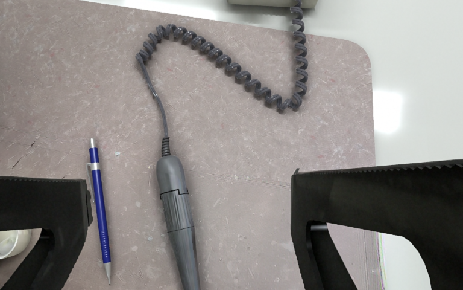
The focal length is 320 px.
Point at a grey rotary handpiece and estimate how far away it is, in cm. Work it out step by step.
Location: (181, 214)
Endpoints: (166, 225), (193, 220)
Apparent span = √((193 − 166)² + (225 − 220)²) = 27 px
Actual span ≈ 2.8 cm
Depth = focal length × actual span ÷ apparent span = 320 × 2.8 ÷ 27 = 33.2 cm
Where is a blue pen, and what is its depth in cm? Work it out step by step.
Location: (95, 156)
Endpoints: (90, 138), (105, 272)
Apparent span = √((105 − 90)² + (272 − 138)²) = 135 px
Actual span ≈ 14.6 cm
Depth = focal length × actual span ÷ apparent span = 320 × 14.6 ÷ 135 = 34.6 cm
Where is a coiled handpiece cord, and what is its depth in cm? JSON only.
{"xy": [146, 45], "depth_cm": 38.2}
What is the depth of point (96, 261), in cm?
34.8
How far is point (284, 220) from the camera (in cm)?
35.7
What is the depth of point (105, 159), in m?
0.371
